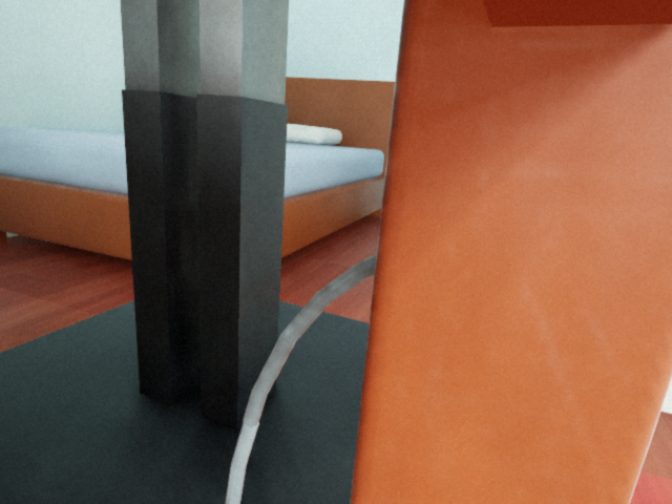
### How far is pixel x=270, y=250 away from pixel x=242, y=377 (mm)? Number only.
141

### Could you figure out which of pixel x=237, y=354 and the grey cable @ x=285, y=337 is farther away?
pixel x=237, y=354

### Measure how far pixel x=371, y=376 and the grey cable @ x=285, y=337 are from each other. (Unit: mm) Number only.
58

